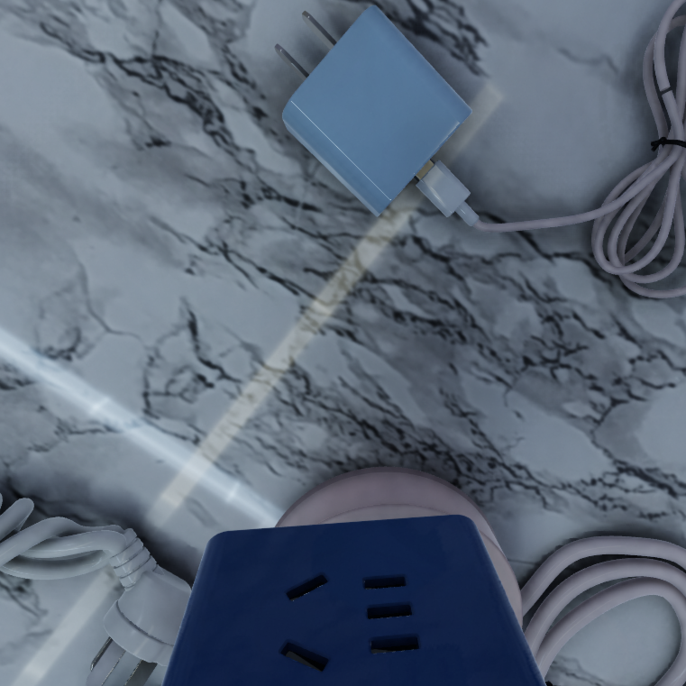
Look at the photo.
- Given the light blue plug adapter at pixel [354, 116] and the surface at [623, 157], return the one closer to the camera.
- The light blue plug adapter at pixel [354, 116].
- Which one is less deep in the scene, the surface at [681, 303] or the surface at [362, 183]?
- The surface at [362, 183].
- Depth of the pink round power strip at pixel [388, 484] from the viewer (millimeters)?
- 179 millimetres.
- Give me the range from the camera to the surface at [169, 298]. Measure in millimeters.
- 183 millimetres.
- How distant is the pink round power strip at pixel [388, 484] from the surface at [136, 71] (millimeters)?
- 167 millimetres.
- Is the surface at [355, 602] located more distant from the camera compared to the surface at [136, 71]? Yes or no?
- No.
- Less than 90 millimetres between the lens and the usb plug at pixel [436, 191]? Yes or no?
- No.
